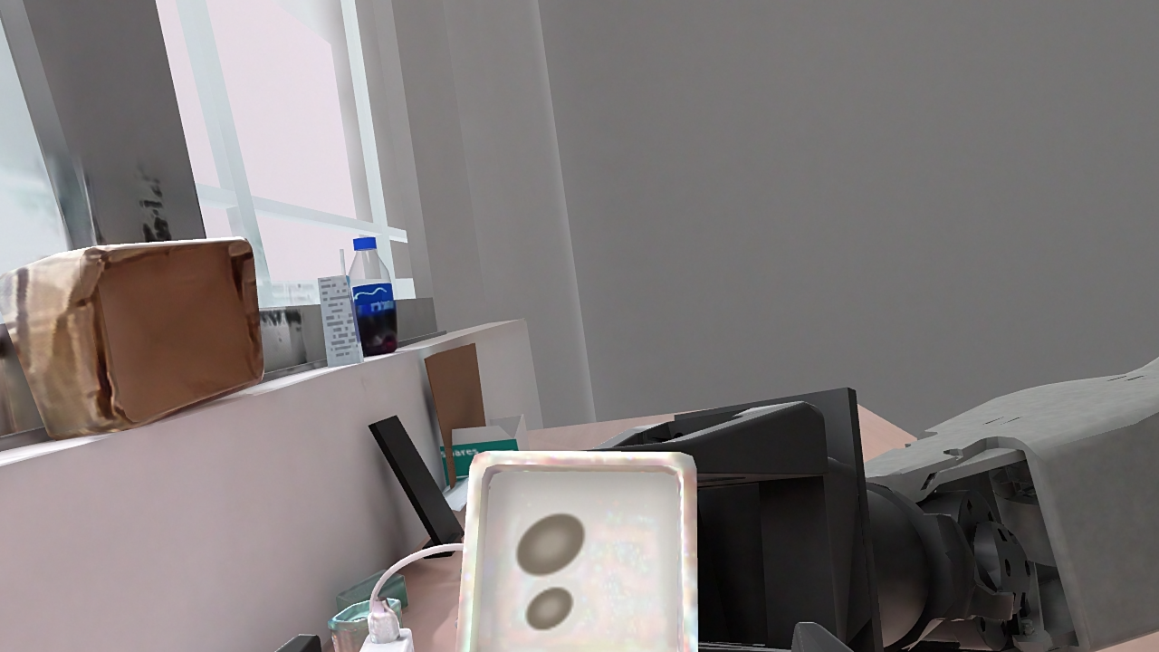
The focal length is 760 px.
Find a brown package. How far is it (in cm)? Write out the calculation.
Location: (164, 298)
Opposite edges: (16, 352), (259, 316)
Apparent size = sqrt((259 - 16)^2 + (352 - 316)^2) = 246 px
Physical size ≈ 18.1 cm
Distance from the camera = focal length * physical size / apparent size = 760 * 18.1 / 246 = 55.9 cm
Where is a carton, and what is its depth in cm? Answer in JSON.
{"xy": [338, 349], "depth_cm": 83.6}
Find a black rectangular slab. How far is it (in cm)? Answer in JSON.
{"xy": [420, 499], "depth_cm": 82.9}
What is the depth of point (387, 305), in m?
1.009
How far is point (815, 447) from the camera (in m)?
0.201
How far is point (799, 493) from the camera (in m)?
0.209
